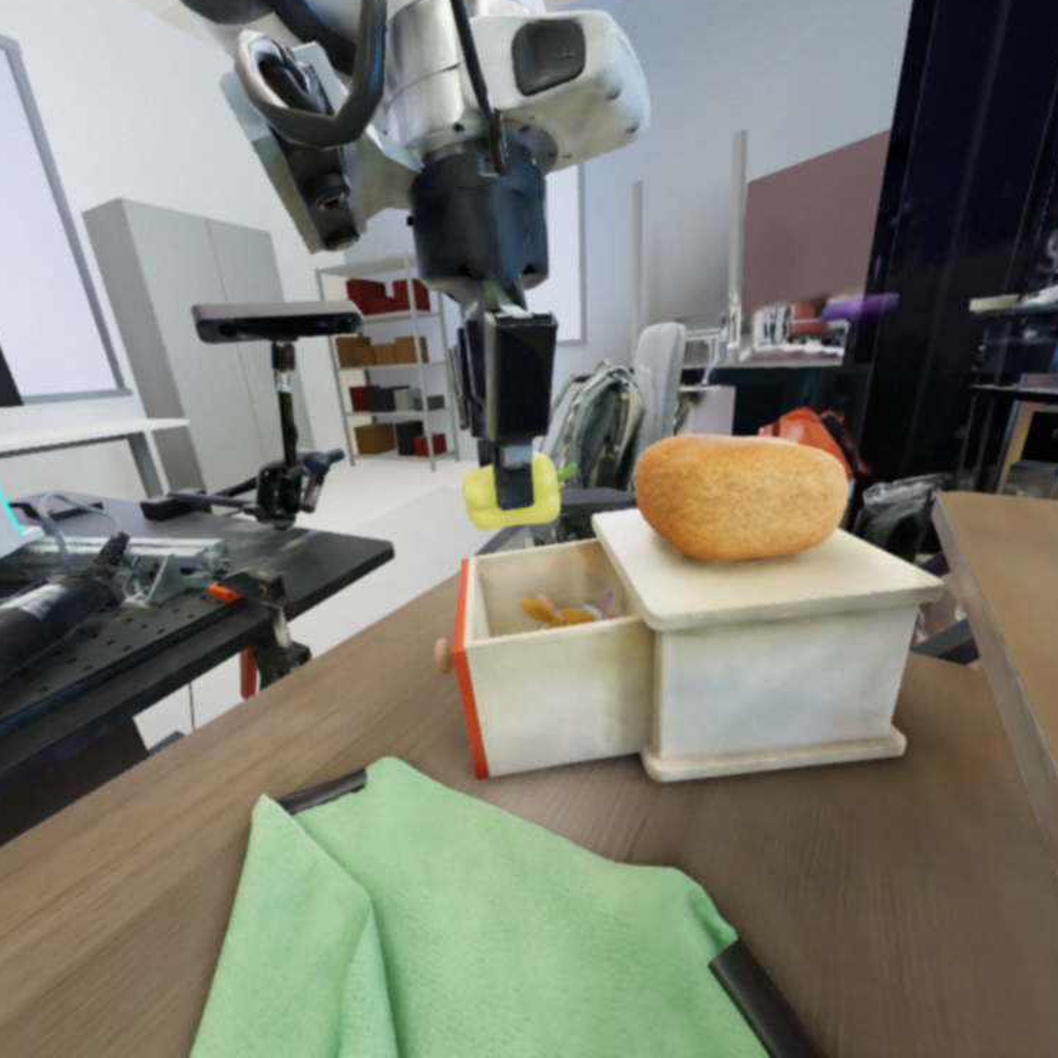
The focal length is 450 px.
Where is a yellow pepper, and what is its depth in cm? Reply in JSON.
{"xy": [483, 505], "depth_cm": 26.4}
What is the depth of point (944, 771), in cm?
24.6
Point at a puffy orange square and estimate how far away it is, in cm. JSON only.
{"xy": [757, 473], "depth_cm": 22.9}
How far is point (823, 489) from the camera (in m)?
0.23
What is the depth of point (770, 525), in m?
0.23
